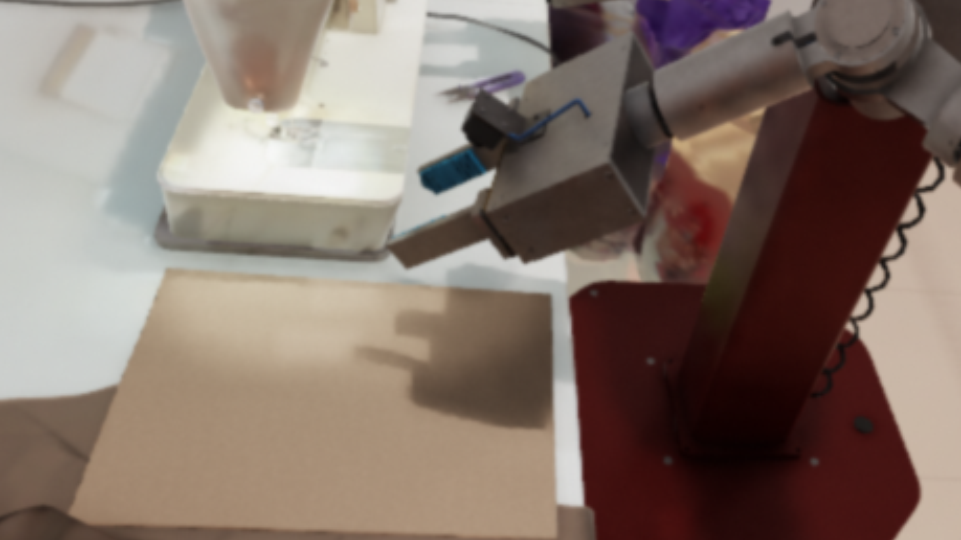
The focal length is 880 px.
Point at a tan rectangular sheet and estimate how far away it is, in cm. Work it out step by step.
Pixel: (279, 442)
Opposite edges: (113, 396), (554, 411)
Span in the image = √((554 − 113)² + (411 − 396)²) = 441 px
Real span ≈ 30.0 cm
Depth = focal length × real span / span in the image = 880 × 30.0 / 441 = 59.9 cm
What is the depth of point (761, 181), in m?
0.953
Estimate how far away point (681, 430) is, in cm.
120.6
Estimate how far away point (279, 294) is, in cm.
68.1
